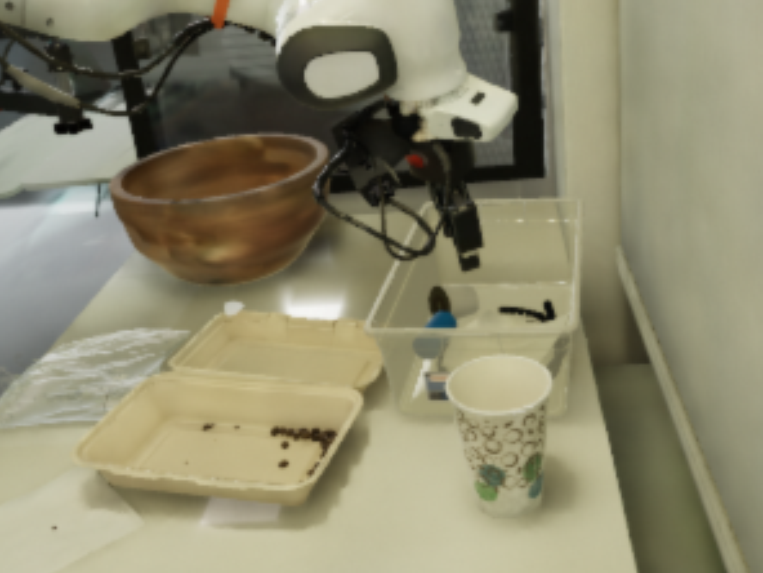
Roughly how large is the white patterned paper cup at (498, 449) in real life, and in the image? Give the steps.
Physical size ≈ 13.4 cm
Endpoints: (498, 356), (498, 518)
Size in pixels = 518 − 356 = 162 px
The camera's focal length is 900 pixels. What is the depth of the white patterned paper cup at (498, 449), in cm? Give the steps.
Distance = focal length × physical size / size in pixels = 900 × 13.4 / 162 = 74.4 cm
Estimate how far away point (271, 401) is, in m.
0.905
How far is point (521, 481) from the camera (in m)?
0.742
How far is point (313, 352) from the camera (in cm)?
103.4
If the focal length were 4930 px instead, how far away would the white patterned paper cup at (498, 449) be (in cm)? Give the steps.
Distance = focal length × physical size / size in pixels = 4930 × 13.4 / 162 = 407.8 cm
